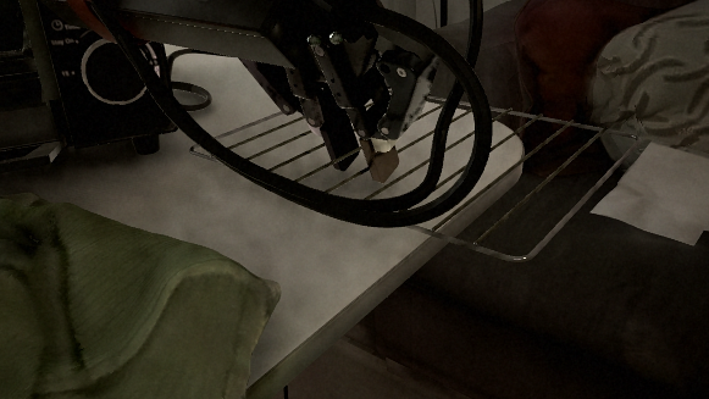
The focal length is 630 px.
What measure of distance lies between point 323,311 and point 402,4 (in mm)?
1763

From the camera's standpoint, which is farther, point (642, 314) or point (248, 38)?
point (642, 314)

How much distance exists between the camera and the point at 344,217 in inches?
8.49

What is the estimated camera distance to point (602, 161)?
46.91 inches

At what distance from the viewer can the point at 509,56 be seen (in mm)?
1122

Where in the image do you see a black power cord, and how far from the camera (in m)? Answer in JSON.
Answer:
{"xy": [193, 88], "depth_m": 0.556}

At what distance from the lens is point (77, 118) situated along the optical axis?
0.412 m

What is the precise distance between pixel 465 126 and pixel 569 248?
56.6 cm

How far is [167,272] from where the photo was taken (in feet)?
0.830

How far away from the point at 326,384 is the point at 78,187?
0.944 m

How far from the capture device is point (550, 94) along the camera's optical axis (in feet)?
3.758

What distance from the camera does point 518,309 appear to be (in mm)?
976

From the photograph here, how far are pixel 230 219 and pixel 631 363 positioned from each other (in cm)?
73.4

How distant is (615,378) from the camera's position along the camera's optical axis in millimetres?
927

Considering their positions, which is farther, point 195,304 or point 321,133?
point 321,133

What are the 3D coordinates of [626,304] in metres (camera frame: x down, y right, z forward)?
(0.145, 0.377, 0.877)

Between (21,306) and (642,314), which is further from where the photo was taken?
(642,314)

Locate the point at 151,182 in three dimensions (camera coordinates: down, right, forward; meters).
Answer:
(-0.011, -0.133, 0.416)

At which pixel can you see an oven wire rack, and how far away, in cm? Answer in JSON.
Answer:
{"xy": [496, 255], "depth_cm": 29.8}
